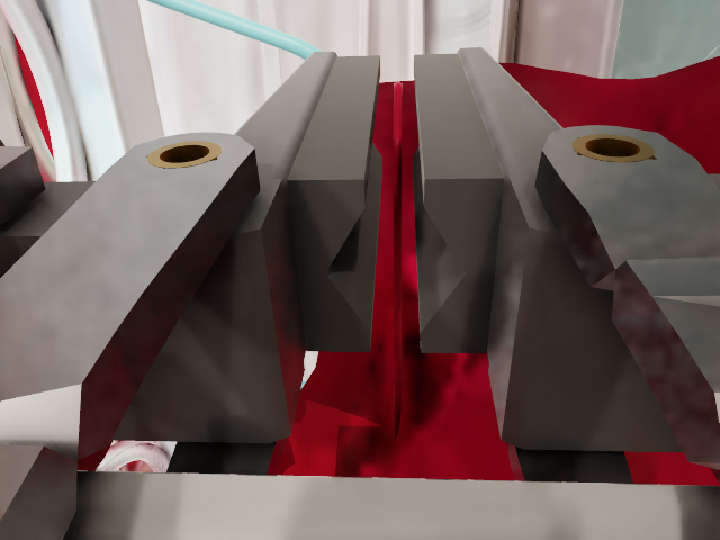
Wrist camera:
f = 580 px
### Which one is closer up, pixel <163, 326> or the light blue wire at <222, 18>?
Pixel <163, 326>.

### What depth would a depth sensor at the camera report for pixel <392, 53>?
14in.

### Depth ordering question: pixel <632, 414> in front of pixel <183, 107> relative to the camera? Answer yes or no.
Yes.

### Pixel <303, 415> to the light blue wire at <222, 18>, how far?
3in.

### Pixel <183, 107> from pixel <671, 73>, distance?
16in.

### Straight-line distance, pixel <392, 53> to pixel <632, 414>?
13in.

